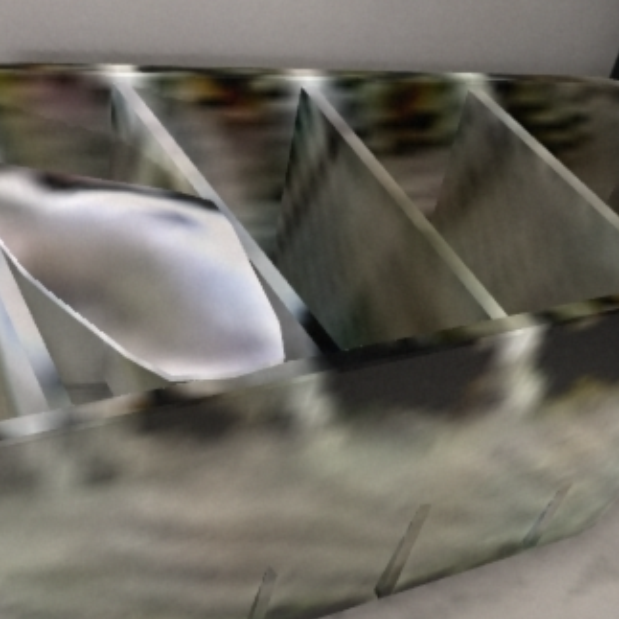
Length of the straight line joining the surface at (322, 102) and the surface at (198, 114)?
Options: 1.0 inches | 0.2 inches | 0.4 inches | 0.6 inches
1.0 inches
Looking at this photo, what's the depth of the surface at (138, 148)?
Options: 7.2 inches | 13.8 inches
7.2 inches
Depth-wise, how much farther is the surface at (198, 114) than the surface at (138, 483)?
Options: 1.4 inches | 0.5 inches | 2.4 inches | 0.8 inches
2.4 inches
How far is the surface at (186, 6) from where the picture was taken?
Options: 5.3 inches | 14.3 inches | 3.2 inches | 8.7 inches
8.7 inches
